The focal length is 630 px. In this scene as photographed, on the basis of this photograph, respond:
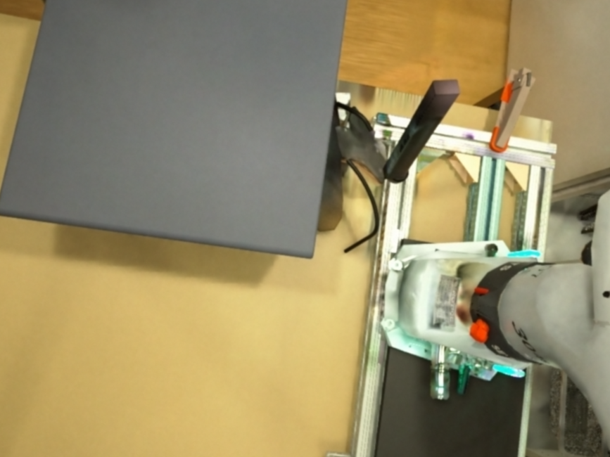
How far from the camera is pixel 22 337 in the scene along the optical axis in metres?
0.807

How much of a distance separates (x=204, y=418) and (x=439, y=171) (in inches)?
18.75

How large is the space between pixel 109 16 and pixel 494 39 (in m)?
1.444

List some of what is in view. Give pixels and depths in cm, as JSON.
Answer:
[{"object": "dark grey box", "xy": [240, 68], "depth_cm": 71.3}]

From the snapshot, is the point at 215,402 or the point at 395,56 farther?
the point at 395,56

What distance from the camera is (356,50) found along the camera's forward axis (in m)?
1.811

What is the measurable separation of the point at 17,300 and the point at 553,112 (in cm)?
129.3

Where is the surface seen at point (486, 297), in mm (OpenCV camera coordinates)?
(206, 79, 711)

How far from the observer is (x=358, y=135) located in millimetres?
870

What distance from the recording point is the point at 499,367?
802 mm

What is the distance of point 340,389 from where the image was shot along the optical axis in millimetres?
862

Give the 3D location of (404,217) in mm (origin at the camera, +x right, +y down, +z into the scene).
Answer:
(136, -15, 860)

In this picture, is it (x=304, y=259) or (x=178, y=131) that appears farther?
(x=304, y=259)

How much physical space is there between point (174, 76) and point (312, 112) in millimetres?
159

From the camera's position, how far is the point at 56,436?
0.802 meters

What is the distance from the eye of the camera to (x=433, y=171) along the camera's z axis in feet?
2.992

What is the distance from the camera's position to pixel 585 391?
1.801 ft

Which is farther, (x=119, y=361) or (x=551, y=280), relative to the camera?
(x=119, y=361)
